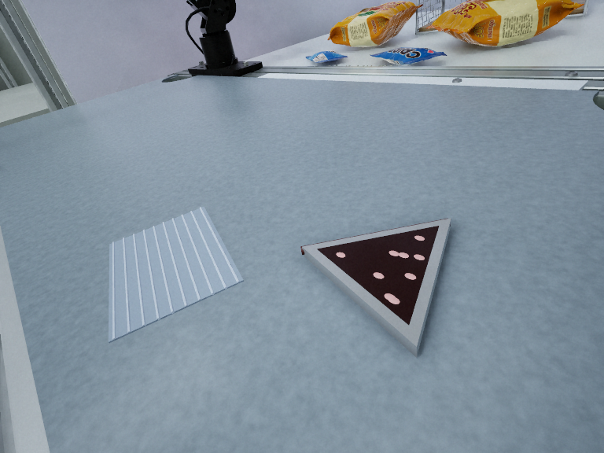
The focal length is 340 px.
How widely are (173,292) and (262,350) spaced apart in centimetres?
6.0

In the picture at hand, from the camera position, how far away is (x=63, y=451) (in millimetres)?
110

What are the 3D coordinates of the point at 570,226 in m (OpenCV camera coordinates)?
(0.120, 0.000, 0.152)

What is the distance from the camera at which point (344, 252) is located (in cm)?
15.5

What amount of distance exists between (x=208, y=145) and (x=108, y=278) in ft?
0.620

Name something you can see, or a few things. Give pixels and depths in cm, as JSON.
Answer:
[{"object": "blue candy bag", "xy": [411, 55], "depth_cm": 50.1}, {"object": "white wire shelf", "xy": [416, 33], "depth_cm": 75.7}]

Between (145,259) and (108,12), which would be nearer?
(145,259)

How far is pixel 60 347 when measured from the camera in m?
0.148

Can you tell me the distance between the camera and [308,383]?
11.4 centimetres

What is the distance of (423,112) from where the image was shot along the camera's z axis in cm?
30.4

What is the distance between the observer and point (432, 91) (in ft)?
1.147

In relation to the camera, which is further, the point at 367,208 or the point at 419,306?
the point at 367,208

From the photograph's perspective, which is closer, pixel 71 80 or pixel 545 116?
pixel 545 116

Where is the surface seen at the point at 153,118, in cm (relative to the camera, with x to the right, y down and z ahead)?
(-20.9, -15.2, 47.8)

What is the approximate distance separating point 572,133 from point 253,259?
8.77 inches

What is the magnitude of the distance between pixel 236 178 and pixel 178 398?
17.1cm

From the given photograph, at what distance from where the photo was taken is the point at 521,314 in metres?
0.121

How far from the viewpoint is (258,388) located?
0.379ft
